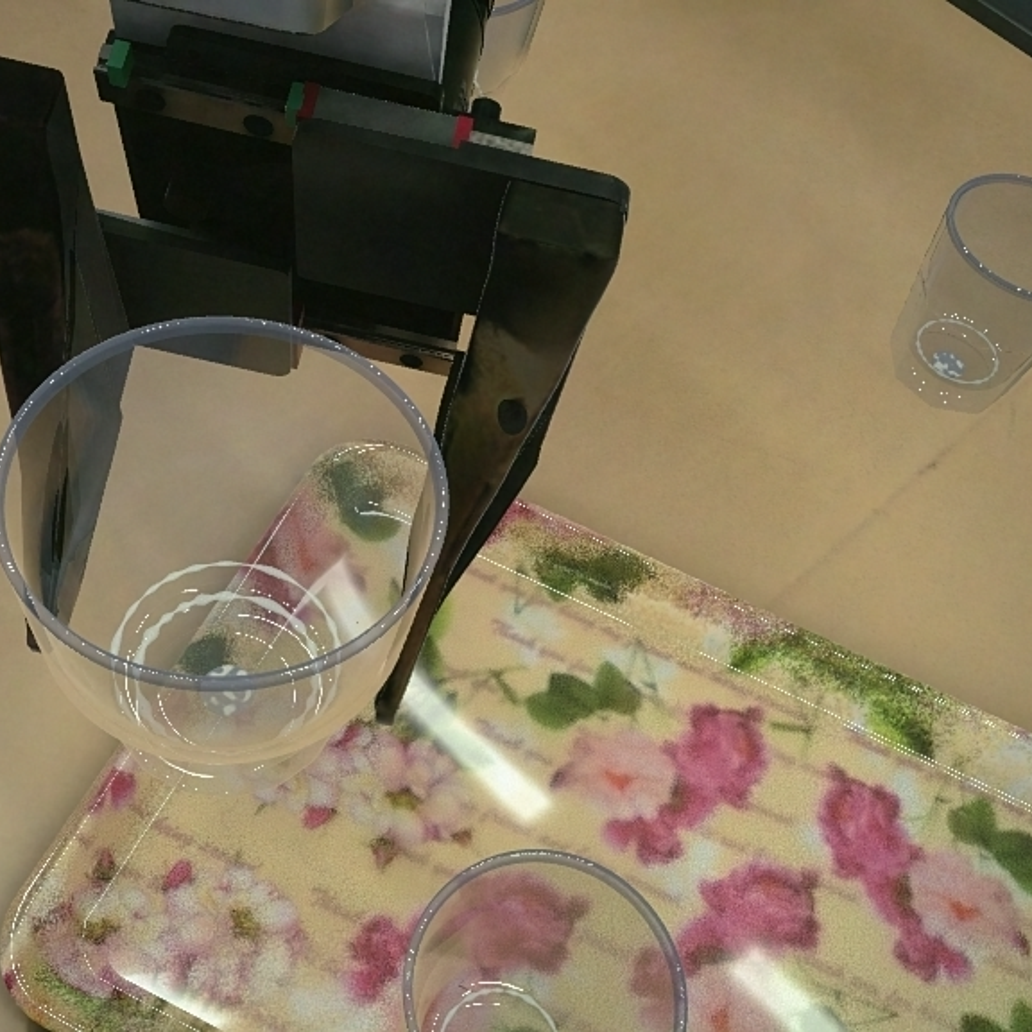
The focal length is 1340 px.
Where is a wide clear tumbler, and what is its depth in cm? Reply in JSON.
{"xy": [219, 525], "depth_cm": 31.6}
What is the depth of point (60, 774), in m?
0.383
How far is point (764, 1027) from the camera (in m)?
0.367
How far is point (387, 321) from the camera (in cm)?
31.8
